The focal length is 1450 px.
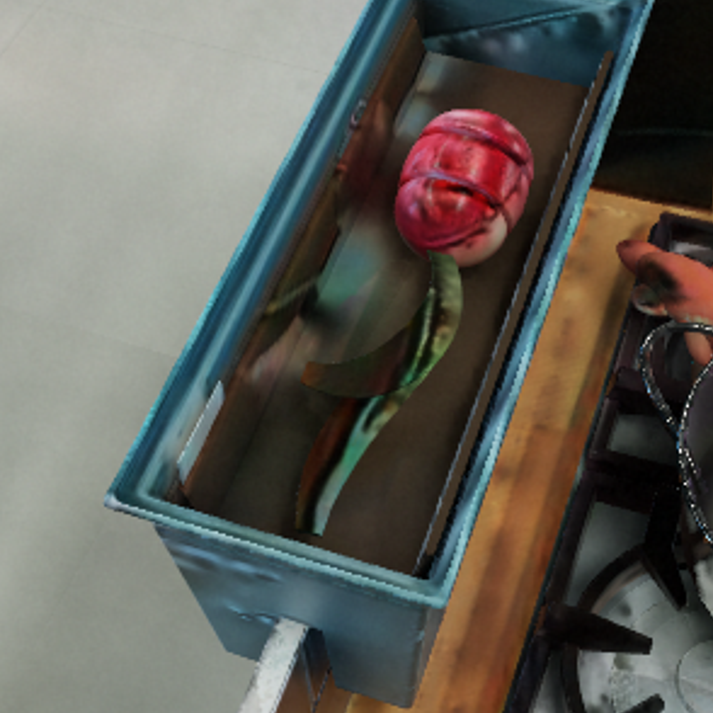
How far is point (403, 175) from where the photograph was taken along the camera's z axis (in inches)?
19.67

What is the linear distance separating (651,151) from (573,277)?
68mm

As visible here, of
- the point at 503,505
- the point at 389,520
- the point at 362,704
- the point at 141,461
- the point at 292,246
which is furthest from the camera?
the point at 503,505

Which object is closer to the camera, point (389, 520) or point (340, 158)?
point (389, 520)

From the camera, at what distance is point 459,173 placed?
0.48 meters

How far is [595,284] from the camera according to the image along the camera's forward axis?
0.66m

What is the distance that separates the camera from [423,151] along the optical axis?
1.621ft

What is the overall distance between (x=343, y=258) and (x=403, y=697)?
0.15 m

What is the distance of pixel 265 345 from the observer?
18.74 inches

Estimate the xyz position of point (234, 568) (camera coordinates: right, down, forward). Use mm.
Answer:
(-36, 63, 441)

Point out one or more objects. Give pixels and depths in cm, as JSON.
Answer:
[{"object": "red artificial flower", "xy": [476, 170], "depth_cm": 48.5}]

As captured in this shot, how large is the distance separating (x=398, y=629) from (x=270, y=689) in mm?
47

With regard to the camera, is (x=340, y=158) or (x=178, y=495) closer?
(x=178, y=495)

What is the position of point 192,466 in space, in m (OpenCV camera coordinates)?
(-0.049, 0.033, 0.446)

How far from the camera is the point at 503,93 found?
56.0 centimetres

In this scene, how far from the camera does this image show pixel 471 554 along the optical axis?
58.5 centimetres

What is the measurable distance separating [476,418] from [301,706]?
0.12m

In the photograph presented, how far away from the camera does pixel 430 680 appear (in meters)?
0.56
